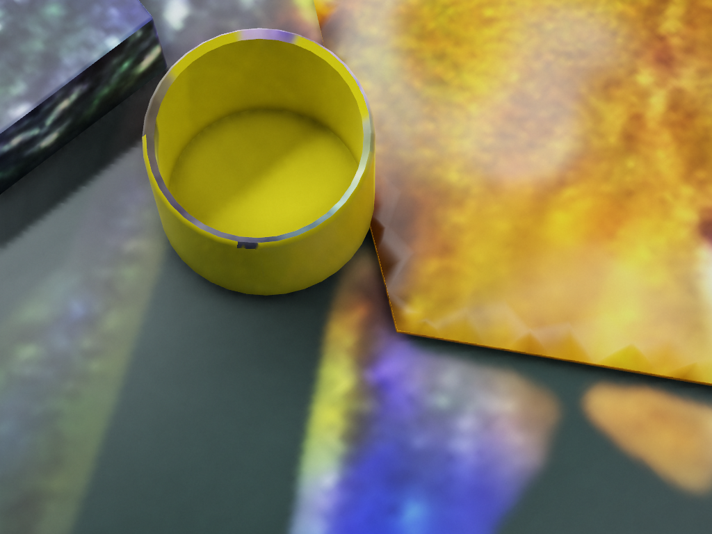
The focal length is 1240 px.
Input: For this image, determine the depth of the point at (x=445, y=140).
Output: 468 millimeters
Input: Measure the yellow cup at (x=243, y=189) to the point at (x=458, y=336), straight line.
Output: 98 millimeters
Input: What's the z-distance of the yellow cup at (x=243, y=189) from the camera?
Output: 466 millimeters
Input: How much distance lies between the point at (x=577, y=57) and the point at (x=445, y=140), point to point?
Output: 62 millimeters
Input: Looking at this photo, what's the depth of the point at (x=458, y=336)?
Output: 449 millimeters
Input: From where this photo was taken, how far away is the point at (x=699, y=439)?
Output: 444 millimeters
